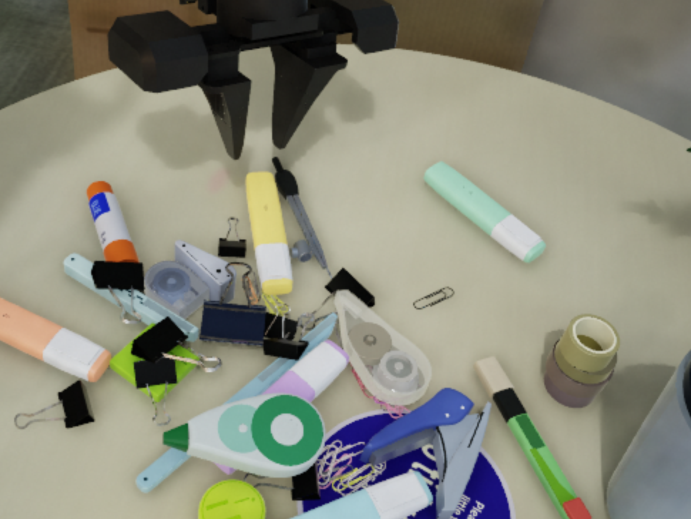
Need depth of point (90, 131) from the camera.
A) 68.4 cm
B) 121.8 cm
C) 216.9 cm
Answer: A
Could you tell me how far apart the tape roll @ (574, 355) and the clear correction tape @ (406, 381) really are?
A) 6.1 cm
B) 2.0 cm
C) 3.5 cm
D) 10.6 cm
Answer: D
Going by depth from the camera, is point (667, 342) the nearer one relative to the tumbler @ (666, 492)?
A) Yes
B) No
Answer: B
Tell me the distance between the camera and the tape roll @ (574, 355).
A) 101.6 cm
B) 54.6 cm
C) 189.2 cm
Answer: B
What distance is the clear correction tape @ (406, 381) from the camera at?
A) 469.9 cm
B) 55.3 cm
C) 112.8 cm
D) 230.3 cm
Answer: B
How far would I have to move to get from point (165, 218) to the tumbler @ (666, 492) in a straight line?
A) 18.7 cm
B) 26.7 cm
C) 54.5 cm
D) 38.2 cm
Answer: D
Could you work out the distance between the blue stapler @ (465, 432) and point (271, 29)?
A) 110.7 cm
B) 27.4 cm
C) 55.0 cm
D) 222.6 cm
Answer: B
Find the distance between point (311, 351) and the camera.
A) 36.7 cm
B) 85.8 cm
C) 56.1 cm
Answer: C
